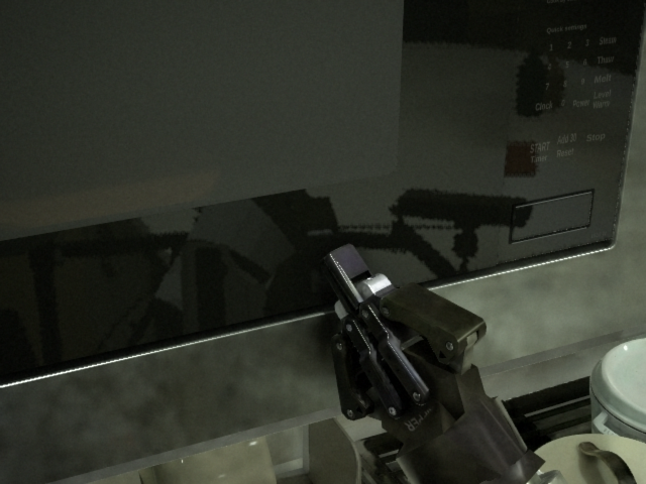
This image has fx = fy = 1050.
Quick check: how far is pixel 40,329 from pixel 334,271? Give it in centimeters. Tell me briefly.
Answer:
The 3D distance between pixel 40,329 and pixel 334,271 comes to 17.7cm.
What depth would a depth sensor at the camera report for pixel 447,460? Give it in centimeters. Tell me briefly.
Answer:
Judging by eye, pixel 447,460 is 60.2cm from the camera.
Estimate depth: pixel 425,97. Give it in centimeters. Tell me briefly.
Answer:
The z-distance from the camera to pixel 425,97 is 65.1cm.
What is the distance between the camera and pixel 334,271? Give it in centimeters. Tell me briefly.
Answer:
The distance between the lens and pixel 334,271 is 64.6cm.
